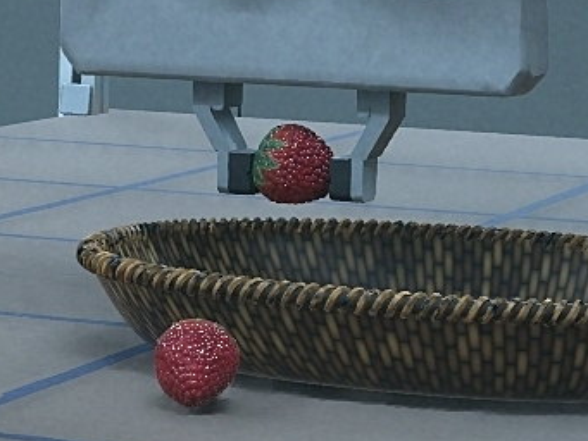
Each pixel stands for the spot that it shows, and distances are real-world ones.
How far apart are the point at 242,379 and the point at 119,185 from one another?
0.67 m

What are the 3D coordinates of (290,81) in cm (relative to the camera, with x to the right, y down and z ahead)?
(-0.1, -5.6, 119.9)

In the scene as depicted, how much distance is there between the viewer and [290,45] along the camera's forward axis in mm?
1196

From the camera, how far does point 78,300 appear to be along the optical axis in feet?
4.45

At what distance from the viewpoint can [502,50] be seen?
3.823ft

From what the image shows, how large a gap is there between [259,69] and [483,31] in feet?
0.31

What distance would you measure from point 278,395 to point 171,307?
0.06 metres

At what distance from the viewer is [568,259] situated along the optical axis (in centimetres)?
128.3

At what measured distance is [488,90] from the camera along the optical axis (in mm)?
1169

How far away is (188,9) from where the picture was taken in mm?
1210

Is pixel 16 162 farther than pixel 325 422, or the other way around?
pixel 16 162

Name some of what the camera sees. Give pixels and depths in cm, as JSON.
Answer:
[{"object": "brown wicker basket", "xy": [407, 305], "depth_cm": 109.6}, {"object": "red strawberry", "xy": [297, 150], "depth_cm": 120.6}]

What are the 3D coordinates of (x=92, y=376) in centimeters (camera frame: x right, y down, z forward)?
(-7.9, 6.1, 116.3)

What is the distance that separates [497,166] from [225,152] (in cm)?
80.1

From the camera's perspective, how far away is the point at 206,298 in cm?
113.8

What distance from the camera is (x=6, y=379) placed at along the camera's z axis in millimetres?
1149

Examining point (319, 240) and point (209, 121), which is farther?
point (319, 240)

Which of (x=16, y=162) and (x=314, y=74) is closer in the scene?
(x=314, y=74)
